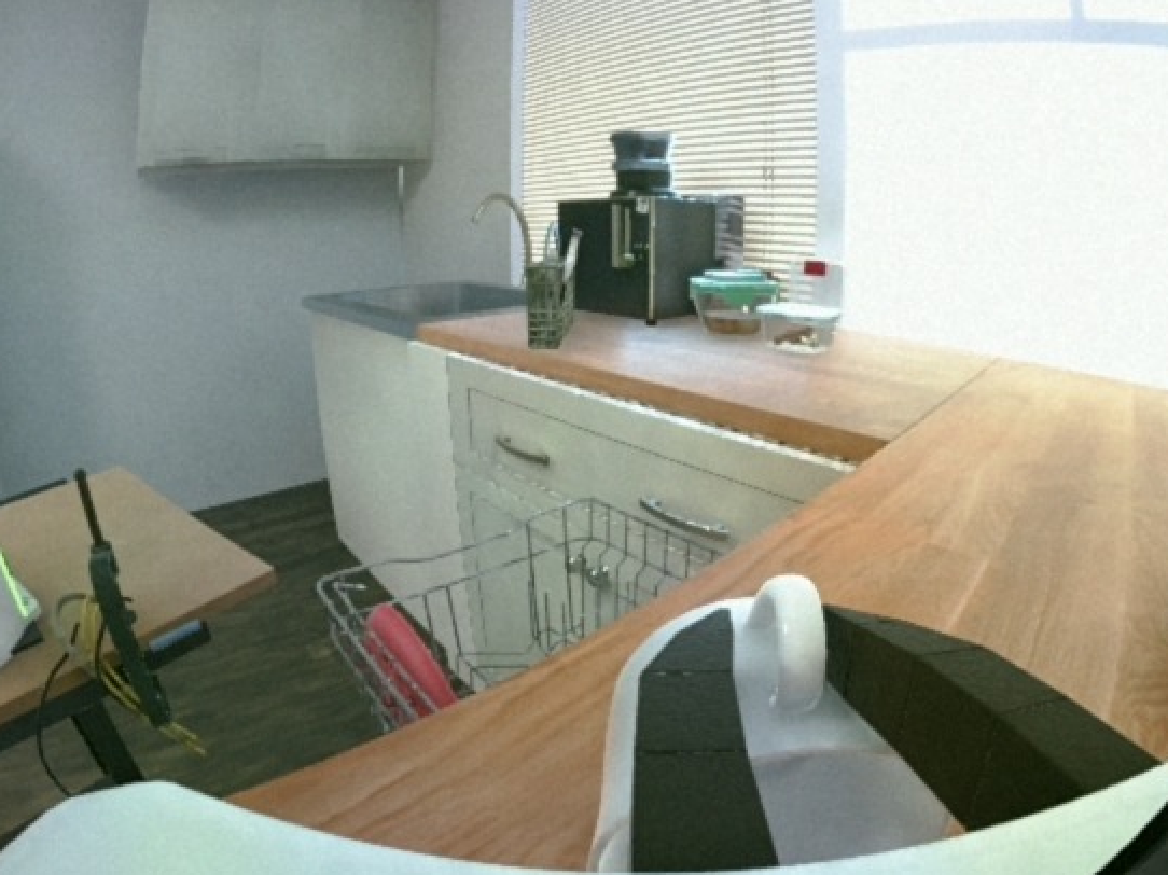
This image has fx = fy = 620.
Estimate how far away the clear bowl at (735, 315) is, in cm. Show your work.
Physical size ≈ 12.1 cm
Edge pixels: (734, 271), (734, 338)
Size in pixels = 338 − 271 = 67 px
Distance from the camera = focal length × physical size ÷ size in pixels = 620 × 12.1 ÷ 67 = 112.0 cm
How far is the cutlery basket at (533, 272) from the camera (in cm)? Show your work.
Physical size ≈ 21.7 cm
Edge pixels: (549, 224), (549, 348)
Size in pixels = 348 − 224 = 124 px
Distance from the camera = focal length × physical size ÷ size in pixels = 620 × 21.7 ÷ 124 = 108.5 cm
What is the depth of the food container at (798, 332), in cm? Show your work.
Physical size ≈ 12.5 cm
Edge pixels: (763, 328), (836, 328)
Size in pixels = 836 − 763 = 73 px
Distance from the camera = focal length × physical size ÷ size in pixels = 620 × 12.5 ÷ 73 = 106.2 cm
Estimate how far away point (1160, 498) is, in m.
0.395
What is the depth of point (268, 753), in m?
1.074
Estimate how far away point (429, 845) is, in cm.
16.5
